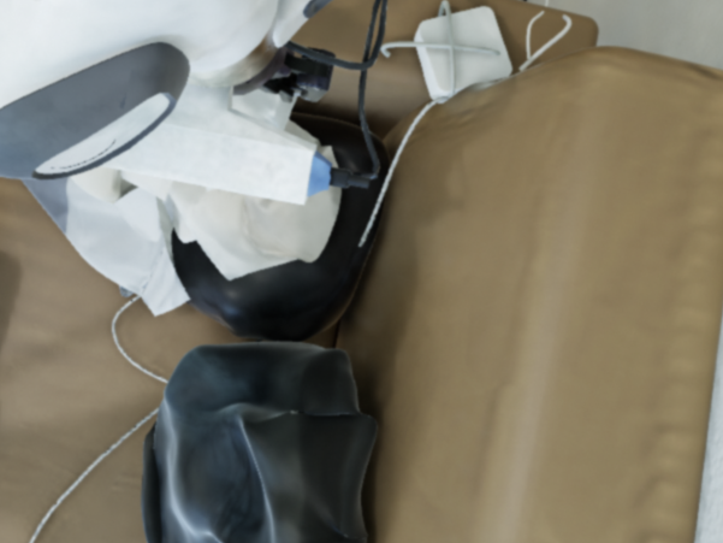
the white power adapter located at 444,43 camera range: 63 cm.
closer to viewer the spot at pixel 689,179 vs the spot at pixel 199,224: The spot at pixel 689,179.
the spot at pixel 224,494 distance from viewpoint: 62 cm.
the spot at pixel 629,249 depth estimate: 50 cm.
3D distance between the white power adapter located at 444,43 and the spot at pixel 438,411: 32 cm.
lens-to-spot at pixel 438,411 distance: 55 cm.
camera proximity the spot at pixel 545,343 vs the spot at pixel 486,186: The spot at pixel 545,343.
